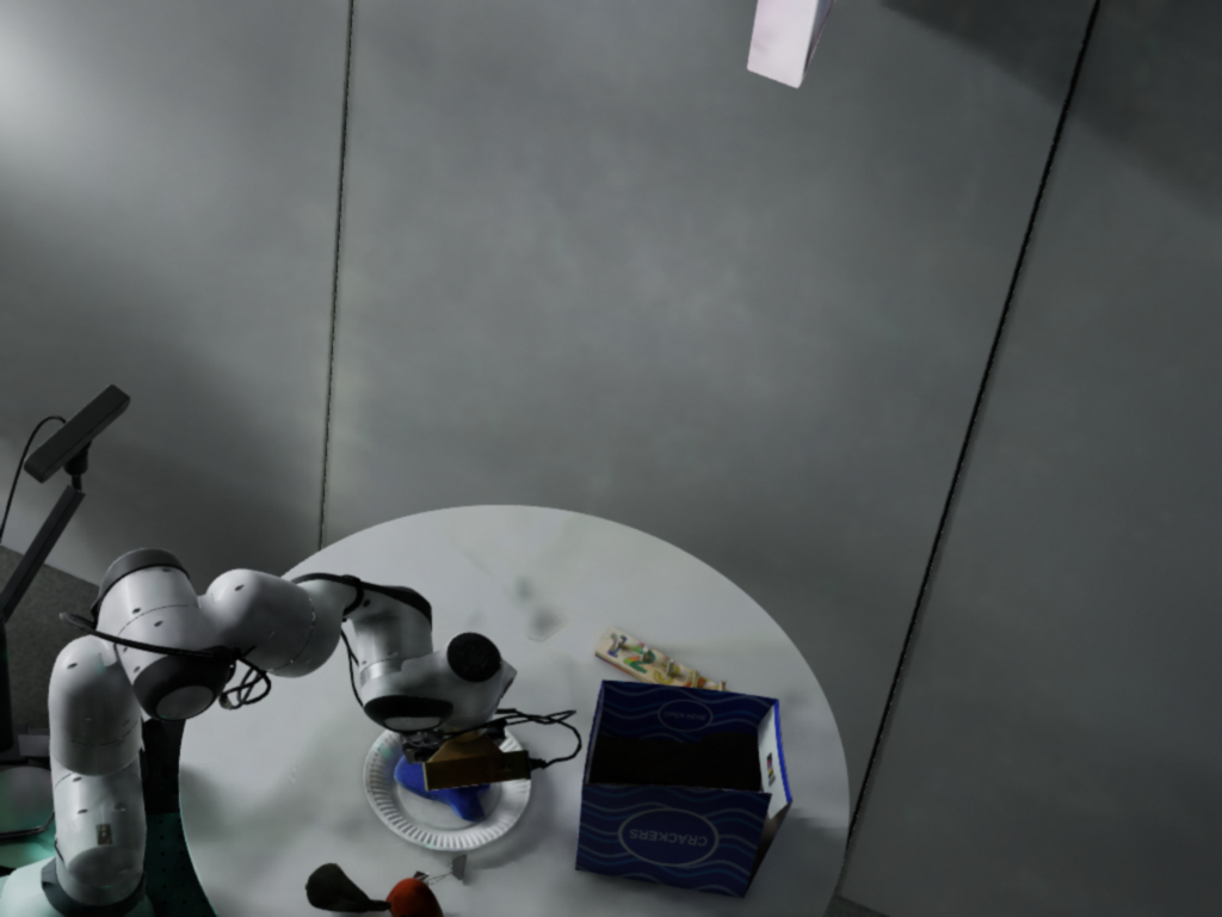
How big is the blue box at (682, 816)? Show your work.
Real span ≈ 27.6 cm
Edge pixels: (672, 886), (702, 689)
Span in pixels = sqrt((702 - 672)^2 + (886 - 689)^2) = 199 px
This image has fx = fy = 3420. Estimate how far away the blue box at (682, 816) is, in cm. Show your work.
Distance = focal length * real span / span in pixels = 3420 * 27.6 / 199 = 474.3 cm
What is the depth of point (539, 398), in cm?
516.2
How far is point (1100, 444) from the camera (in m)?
4.73
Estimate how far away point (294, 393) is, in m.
5.40
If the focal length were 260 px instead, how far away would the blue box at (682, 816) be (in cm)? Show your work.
Distance = focal length * real span / span in pixels = 260 * 27.6 / 199 = 36.1 cm
